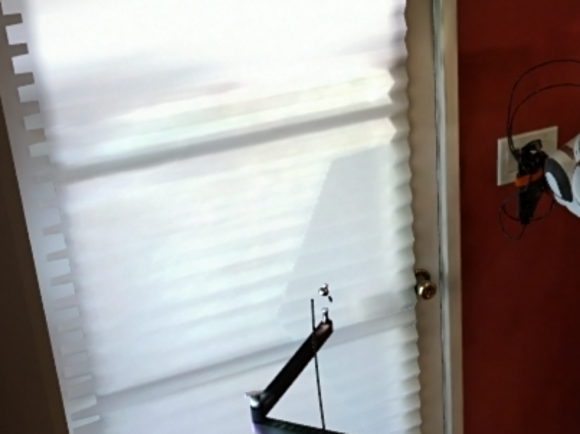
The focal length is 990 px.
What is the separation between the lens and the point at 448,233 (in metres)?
2.416

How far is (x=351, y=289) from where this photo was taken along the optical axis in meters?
2.384

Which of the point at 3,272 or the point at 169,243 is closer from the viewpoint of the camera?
the point at 3,272

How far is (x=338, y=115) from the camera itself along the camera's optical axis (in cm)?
218.6

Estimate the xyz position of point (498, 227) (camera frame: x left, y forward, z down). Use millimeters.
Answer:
(-529, 2488, 27)

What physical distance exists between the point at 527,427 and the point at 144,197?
1363mm

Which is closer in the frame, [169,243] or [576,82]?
[169,243]

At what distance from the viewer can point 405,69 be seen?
2207 millimetres

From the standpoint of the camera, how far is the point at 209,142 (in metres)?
2.103

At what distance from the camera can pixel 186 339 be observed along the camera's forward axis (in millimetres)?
2271

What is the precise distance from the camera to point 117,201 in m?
2.092

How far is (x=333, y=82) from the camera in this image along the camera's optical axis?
7.077 ft

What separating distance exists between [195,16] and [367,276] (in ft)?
2.543

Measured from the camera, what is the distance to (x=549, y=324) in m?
2.681

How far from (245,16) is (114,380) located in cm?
85.9

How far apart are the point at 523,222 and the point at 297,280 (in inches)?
21.32

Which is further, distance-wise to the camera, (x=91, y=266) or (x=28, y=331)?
(x=91, y=266)

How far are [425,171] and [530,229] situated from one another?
376mm

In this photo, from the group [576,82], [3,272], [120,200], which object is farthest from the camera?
[576,82]

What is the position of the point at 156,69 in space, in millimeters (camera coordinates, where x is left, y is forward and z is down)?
(269, 1999, -298)

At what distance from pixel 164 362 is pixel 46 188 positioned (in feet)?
1.664

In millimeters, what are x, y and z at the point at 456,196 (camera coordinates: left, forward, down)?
(-404, 2380, -50)

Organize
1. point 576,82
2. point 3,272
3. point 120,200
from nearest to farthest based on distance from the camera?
point 3,272 → point 120,200 → point 576,82
